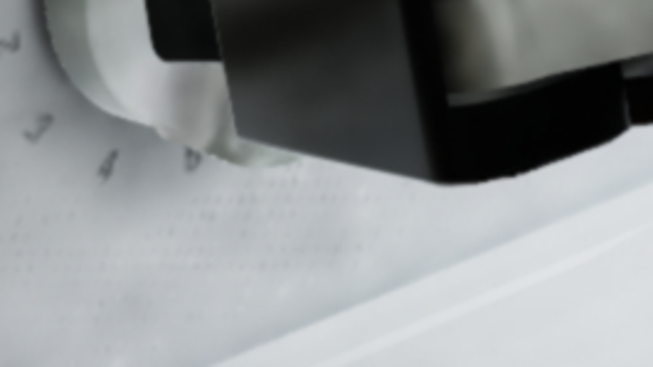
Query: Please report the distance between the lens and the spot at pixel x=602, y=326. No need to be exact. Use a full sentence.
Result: The spot at pixel x=602, y=326 is at a depth of 80cm.
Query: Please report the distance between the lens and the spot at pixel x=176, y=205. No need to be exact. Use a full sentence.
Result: The spot at pixel x=176, y=205 is at a depth of 60cm.
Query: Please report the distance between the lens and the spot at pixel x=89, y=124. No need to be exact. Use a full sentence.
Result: The spot at pixel x=89, y=124 is at a depth of 58cm.
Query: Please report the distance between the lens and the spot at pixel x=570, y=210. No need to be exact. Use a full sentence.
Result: The spot at pixel x=570, y=210 is at a depth of 65cm.
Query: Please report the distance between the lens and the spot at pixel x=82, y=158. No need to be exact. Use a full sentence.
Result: The spot at pixel x=82, y=158 is at a depth of 58cm.
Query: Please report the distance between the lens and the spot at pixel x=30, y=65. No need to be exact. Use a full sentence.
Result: The spot at pixel x=30, y=65 is at a depth of 57cm.
